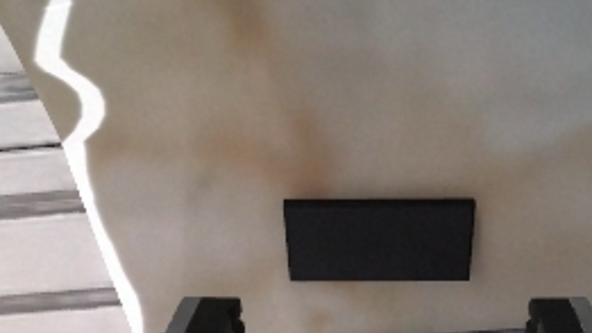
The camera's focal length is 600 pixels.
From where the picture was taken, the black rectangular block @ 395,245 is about 8.0 inches away.
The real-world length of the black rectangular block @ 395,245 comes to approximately 2.5 inches.
